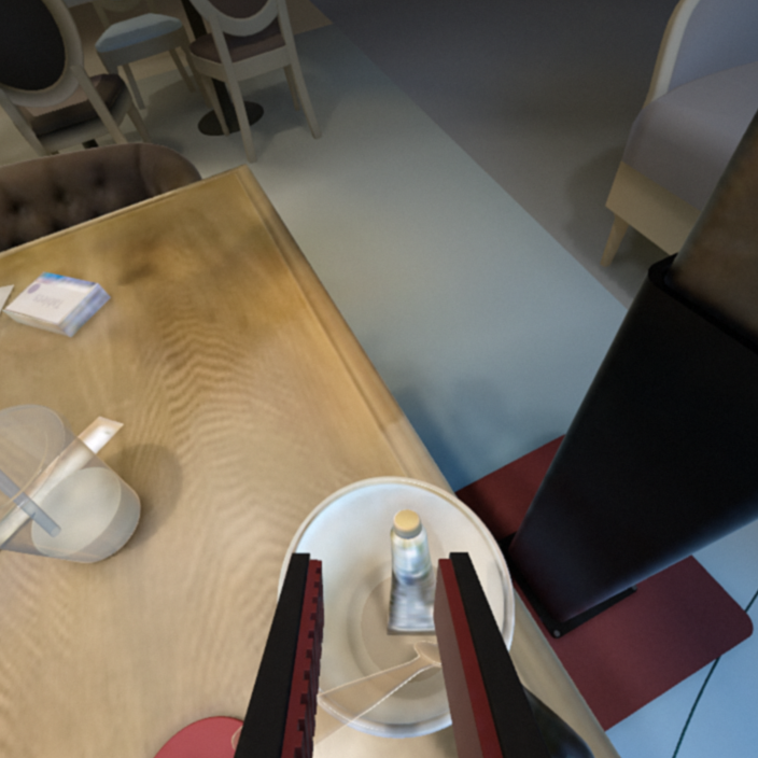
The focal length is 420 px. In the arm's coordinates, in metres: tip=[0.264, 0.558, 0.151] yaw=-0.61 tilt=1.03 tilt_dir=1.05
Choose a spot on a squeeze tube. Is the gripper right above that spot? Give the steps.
Squeeze tube: at (413, 606)
Going straight down, the gripper lands at: (411, 648)
Error right in the picture ≈ 0.004 m
Error up in the picture ≈ 0.017 m
Picture right, in the arm's axes = (cos(yaw), sin(yaw)) = (cos(-0.61), sin(-0.61)) = (0.820, -0.573)
Picture up, in the arm's axes = (-sin(yaw), cos(yaw)) = (0.573, 0.820)
Move = error right · picture right + error up · picture up = 0.004 · (0.820, -0.573) + 0.017 · (0.573, 0.820) = (0.013, 0.012) m
New position = tip + move = (0.264, 0.558) + (0.013, 0.012) = (0.277, 0.570) m
Length of the move = √(0.013² + 0.012²) = 0.018 m
Lined up (within 0.02 m)? 0.018 < 0.02, so yes
